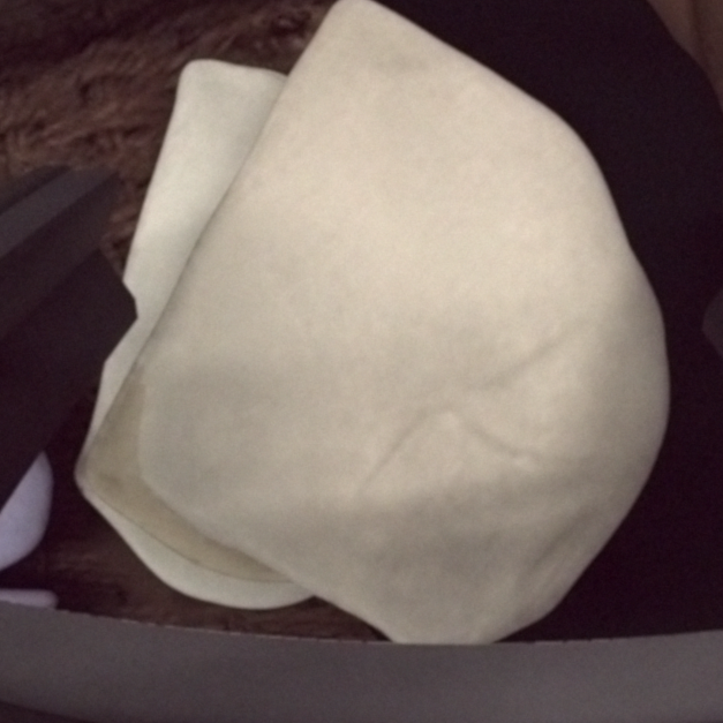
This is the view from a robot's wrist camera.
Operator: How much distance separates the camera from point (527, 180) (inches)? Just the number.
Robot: 4
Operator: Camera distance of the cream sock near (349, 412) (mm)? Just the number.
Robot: 109
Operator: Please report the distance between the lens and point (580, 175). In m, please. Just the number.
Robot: 0.10
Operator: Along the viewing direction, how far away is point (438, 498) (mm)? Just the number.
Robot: 108
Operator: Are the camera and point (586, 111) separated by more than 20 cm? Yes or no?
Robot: no
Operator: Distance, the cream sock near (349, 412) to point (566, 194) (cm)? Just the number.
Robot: 4
